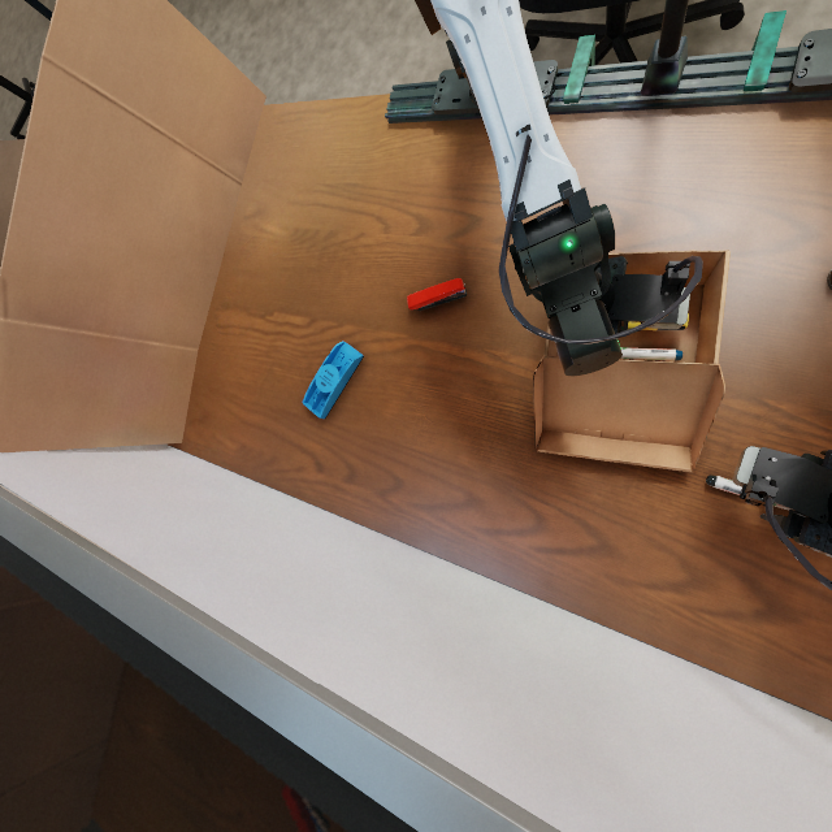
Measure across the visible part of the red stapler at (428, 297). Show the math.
Real span ≈ 10.2 cm
Edge pixels: (408, 304), (465, 286)
Span in the image = √((465 - 408)² + (304 - 286)²) = 60 px
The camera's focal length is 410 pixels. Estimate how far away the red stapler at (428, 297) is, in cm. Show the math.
Depth = focal length · real span / span in the image = 410 · 10.2 / 60 = 69.7 cm
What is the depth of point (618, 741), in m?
0.352
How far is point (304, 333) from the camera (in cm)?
83.1
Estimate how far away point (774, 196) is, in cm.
54.3
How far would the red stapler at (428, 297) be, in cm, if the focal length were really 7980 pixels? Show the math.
Depth = focal length · real span / span in the image = 7980 · 10.2 / 60 = 1356.6 cm
